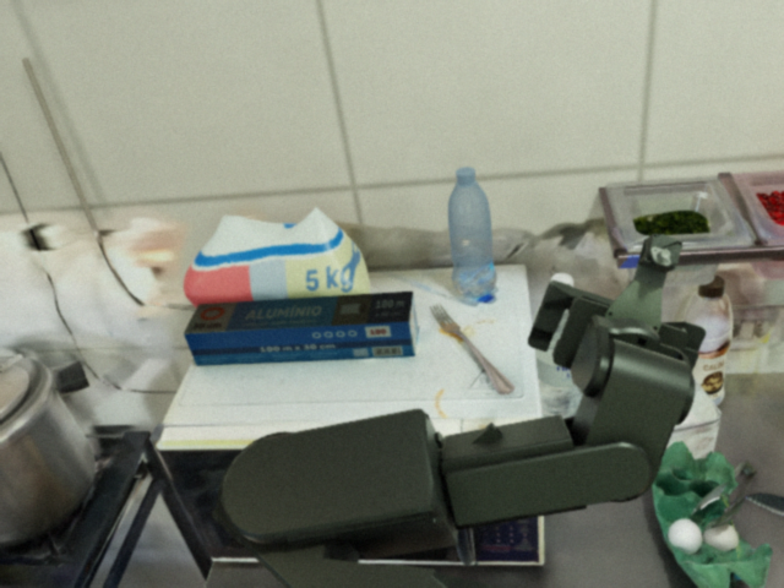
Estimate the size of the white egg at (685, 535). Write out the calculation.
Actual size ≈ 4.3 cm
Edge pixels: (675, 546), (696, 525)
Size in the image = sqrt((696 - 675)^2 + (546 - 525)^2) = 30 px
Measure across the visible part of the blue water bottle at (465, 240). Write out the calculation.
Actual size ≈ 6.1 cm
Edge pixels: (450, 242), (492, 239)
Size in the image = sqrt((492 - 450)^2 + (242 - 239)^2) = 42 px
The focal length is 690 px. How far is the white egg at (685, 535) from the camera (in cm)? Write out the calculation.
Depth = focal length * actual size / size in the image = 690 * 4.3 / 30 = 98.9 cm
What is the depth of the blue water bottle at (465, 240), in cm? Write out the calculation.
Depth = focal length * actual size / size in the image = 690 * 6.1 / 42 = 100.2 cm
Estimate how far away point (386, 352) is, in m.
0.97
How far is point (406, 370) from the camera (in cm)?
95.3
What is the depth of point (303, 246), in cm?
103.0
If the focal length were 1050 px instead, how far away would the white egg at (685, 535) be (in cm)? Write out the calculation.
Depth = focal length * actual size / size in the image = 1050 * 4.3 / 30 = 150.5 cm
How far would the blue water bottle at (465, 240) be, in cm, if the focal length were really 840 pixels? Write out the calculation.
Depth = focal length * actual size / size in the image = 840 * 6.1 / 42 = 122.0 cm
